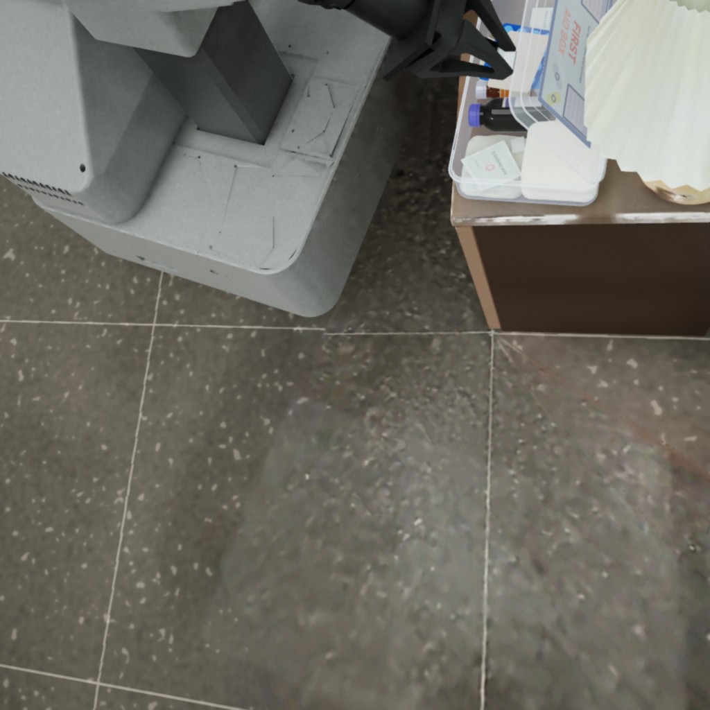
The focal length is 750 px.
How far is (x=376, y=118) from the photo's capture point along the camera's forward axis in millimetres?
1138

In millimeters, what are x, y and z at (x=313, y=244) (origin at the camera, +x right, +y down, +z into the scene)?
(-59, -158, 1072)

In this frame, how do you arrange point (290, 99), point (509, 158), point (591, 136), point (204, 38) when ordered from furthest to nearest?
point (290, 99)
point (204, 38)
point (509, 158)
point (591, 136)

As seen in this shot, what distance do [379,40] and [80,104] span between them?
0.43m

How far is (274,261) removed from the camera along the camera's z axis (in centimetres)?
104.9

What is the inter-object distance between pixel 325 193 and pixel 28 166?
426 millimetres

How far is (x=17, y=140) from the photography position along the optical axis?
3.500ft

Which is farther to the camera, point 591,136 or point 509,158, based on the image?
point 509,158

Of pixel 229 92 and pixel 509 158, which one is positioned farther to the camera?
pixel 229 92

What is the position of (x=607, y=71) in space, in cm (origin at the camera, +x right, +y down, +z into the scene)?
(21.4, -24.0, 63.6)

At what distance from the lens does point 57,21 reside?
0.98 metres

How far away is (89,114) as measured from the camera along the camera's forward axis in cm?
101.4

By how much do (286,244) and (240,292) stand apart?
206 millimetres

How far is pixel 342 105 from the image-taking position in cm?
109.1

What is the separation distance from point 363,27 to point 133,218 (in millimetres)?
447

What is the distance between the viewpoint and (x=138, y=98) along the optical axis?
1.06 metres

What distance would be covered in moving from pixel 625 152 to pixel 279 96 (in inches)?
24.29

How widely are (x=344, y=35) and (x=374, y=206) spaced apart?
0.26 meters

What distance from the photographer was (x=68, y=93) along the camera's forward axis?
1.01 meters

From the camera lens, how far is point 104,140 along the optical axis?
1.03m

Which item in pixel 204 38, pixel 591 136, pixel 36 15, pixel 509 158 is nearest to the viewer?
pixel 591 136

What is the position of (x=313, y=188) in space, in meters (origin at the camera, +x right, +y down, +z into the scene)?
(-0.059, -0.236, 1.066)

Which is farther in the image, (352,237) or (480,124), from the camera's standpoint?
(352,237)
